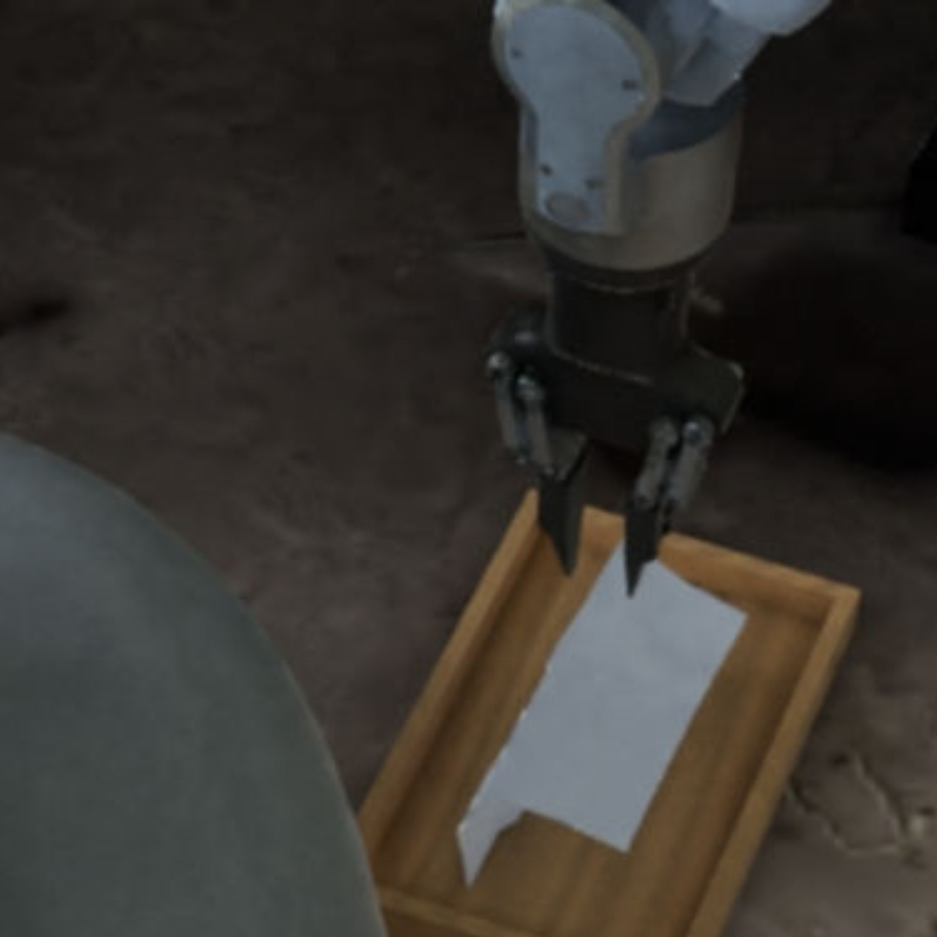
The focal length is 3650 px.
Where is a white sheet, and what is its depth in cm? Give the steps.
Pixel: (663, 660)
Edge pixels: (530, 703), (662, 774)
Size in the image = √((662 − 530)² + (774 − 703)²) = 150 px
Physical size ≈ 6.0 cm
Distance = focal length × physical size ÷ size in the image = 3650 × 6.0 ÷ 150 = 146.0 cm
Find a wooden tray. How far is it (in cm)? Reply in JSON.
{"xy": [441, 930], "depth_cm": 143.1}
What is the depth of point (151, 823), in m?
1.15
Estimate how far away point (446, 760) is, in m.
1.50
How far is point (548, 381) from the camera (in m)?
1.33
